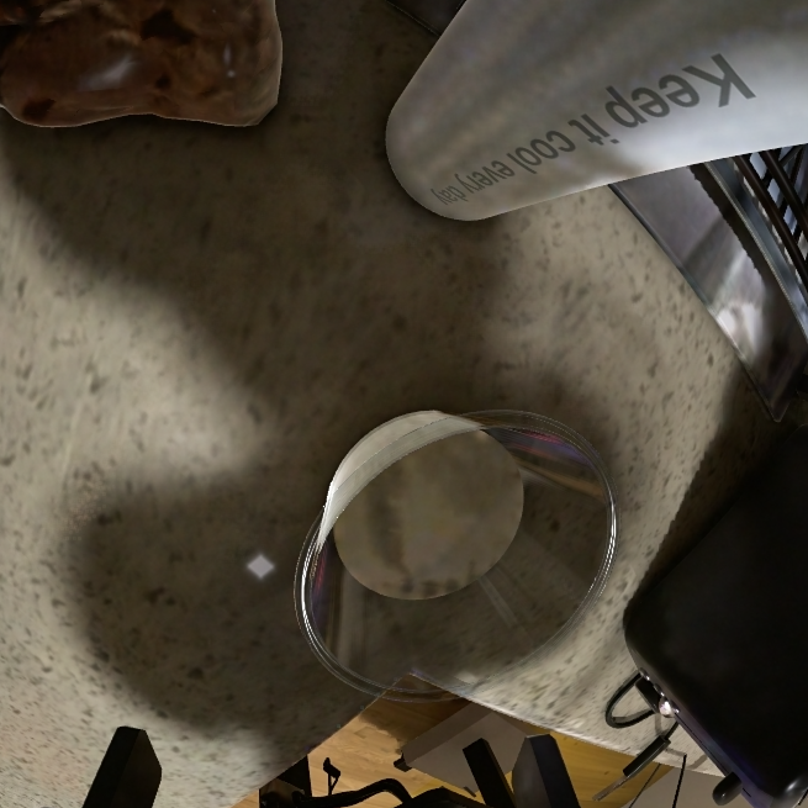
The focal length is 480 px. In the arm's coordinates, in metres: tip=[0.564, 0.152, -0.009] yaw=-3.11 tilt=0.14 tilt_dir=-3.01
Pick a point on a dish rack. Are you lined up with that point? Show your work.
Dish rack: pixel (762, 196)
Spot straight below the gripper: (313, 580)
Offset right in the image: about 0.191 m
Offset up in the image: about 0.154 m
Image right, in the arm's axes = (cos(yaw), sin(yaw)) = (cos(-3.11), sin(-3.11)) = (-1.000, -0.032)
Image up, in the arm's axes = (-sin(yaw), cos(yaw)) = (0.032, -1.000)
Move = offset right * image right + offset up * image up = 0.191 * (-1.000, -0.032) + 0.154 * (0.032, -1.000) = (-0.186, -0.160) m
New position = tip + move = (0.564, 0.152) + (-0.186, -0.160) = (0.378, -0.008) m
Distance to move = sqrt((-0.186)^2 + (-0.160)^2) = 0.245 m
Lined up (within 0.02 m)? 0.245 >= 0.02, so no
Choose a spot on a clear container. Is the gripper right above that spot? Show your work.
Clear container: pixel (494, 497)
Spot straight below the gripper: (313, 580)
Offset right in the image: about 0.090 m
Offset up in the image: about 0.004 m
Image right, in the arm's axes = (cos(yaw), sin(yaw)) = (cos(-3.11), sin(-3.11)) = (-1.000, -0.032)
Image up, in the arm's axes = (-sin(yaw), cos(yaw)) = (0.032, -1.000)
Move = offset right * image right + offset up * image up = 0.090 * (-1.000, -0.032) + 0.004 * (0.032, -1.000) = (-0.090, -0.007) m
New position = tip + move = (0.564, 0.152) + (-0.090, -0.007) = (0.474, 0.145) m
Distance to move = sqrt((-0.090)^2 + (-0.007)^2) = 0.090 m
Lined up (within 0.02 m)? 0.090 >= 0.02, so no
